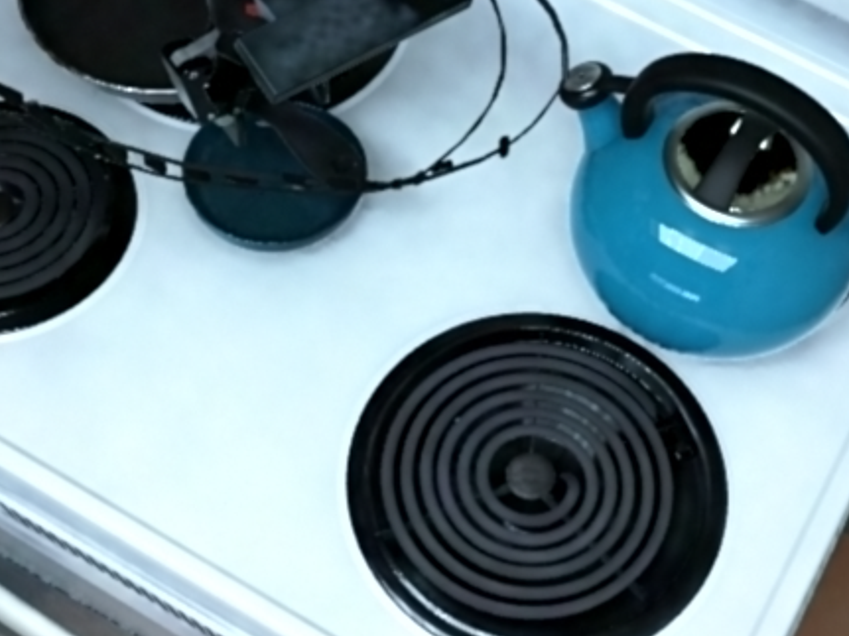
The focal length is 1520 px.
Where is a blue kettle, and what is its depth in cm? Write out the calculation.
Location: (794, 272)
Edge pixels: (707, 53), (726, 360)
Apparent size = √((726 - 707)² + (360 - 53)²) = 308 px
Real size ≈ 20.2 cm
Depth = focal length · real size / apparent size = 1520 · 20.2 / 308 = 99.7 cm
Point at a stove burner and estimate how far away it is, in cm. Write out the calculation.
Location: (526, 483)
Edge pixels: (390, 432), (668, 521)
Apparent size = √((668 - 390)² + (521 - 432)²) = 292 px
Real size ≈ 18.6 cm
Depth = focal length · real size / apparent size = 1520 · 18.6 / 292 = 96.8 cm
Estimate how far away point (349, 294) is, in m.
1.034
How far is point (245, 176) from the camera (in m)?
0.821
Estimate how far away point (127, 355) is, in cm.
99.0
